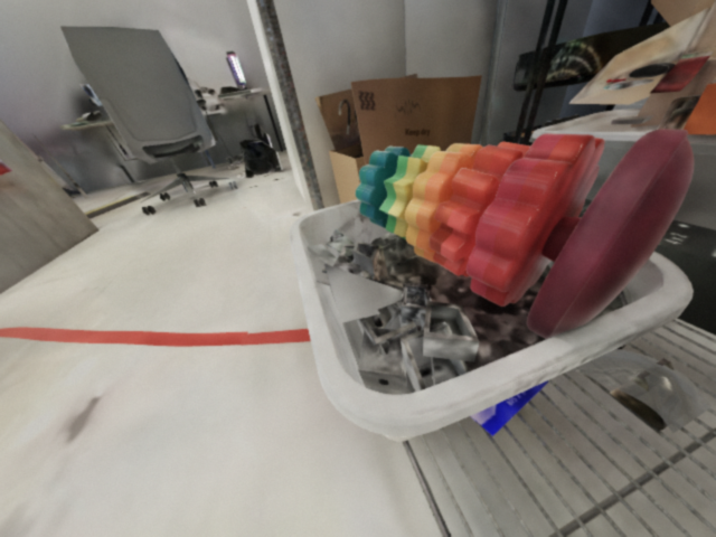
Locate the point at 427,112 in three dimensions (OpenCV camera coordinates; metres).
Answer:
(0.222, -0.495, 0.732)

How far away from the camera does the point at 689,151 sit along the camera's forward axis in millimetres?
124

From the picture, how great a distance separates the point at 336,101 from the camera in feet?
2.930

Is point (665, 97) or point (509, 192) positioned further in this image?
point (665, 97)

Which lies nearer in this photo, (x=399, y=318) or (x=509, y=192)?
(x=509, y=192)

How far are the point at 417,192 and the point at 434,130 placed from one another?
27.74 inches

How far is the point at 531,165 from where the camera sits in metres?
0.150

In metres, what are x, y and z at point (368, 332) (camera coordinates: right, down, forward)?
(0.009, 0.053, 0.189)

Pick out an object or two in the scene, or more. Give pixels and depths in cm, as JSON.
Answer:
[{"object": "pale triangular sheet", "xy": [358, 304], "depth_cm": 20.4}, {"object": "red scalloped ring", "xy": [565, 188], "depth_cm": 15.6}, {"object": "rainbow coloured toy", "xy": [663, 165], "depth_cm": 11.3}]

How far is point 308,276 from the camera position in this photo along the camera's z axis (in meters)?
0.249

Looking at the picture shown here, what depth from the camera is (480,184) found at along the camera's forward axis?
0.573 feet

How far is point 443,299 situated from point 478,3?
1.298 meters

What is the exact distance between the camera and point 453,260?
205 millimetres

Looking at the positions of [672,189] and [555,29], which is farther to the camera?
[555,29]

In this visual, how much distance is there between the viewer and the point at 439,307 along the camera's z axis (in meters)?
0.171

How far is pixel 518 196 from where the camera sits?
154mm

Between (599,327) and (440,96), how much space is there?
2.693 ft

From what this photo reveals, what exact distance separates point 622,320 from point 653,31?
1.220 m
